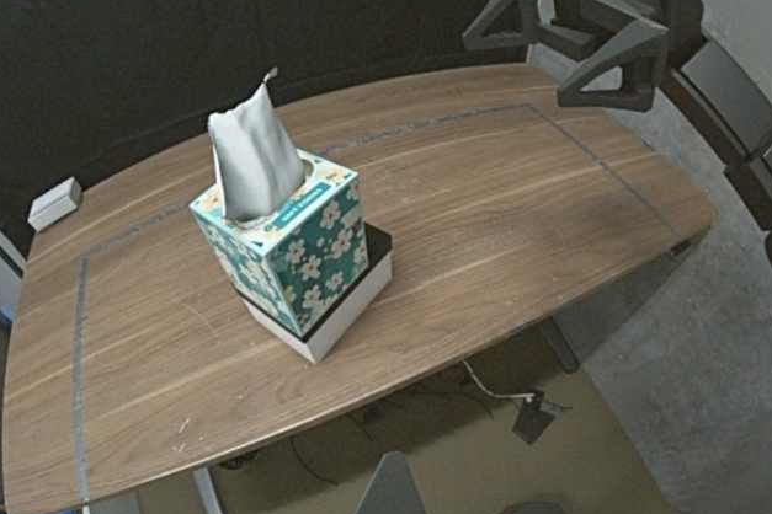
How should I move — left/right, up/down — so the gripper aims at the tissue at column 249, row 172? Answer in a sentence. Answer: Aiming the tool tip at the tissue at column 249, row 172 without moving forward requires 111 mm to the left and 59 mm up.
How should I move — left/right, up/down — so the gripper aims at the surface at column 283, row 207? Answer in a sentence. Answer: Aiming the tool tip at the surface at column 283, row 207 without moving forward requires 95 mm to the left and 27 mm up.
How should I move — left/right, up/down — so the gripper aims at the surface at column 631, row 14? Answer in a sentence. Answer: Aiming the tool tip at the surface at column 631, row 14 without moving forward requires 145 mm to the right and 177 mm up.
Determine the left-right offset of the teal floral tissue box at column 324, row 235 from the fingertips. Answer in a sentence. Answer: Lining my fingers up with the teal floral tissue box at column 324, row 235 takes a sideways move of 66 mm to the left.
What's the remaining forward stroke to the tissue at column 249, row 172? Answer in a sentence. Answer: The approach-axis offset between the TCP and the tissue at column 249, row 172 is 200 mm.
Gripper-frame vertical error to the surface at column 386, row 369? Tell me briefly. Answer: Go 180 mm down.
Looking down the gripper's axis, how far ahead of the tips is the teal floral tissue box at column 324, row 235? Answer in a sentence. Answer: Counting only the direction the gripper points, the teal floral tissue box at column 324, row 235 is ahead of the jaw tips by 242 mm.
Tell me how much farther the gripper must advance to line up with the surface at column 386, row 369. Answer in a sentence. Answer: Only counting the approach direction, the surface at column 386, row 369 is forward of the fingertip plane by 299 mm.
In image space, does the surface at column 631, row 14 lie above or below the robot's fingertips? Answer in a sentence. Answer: In the shot, the surface at column 631, row 14 is above the robot's fingertips.
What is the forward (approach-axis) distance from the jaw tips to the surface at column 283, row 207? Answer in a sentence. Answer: The approach depth from the fingertips to the surface at column 283, row 207 is about 225 mm.
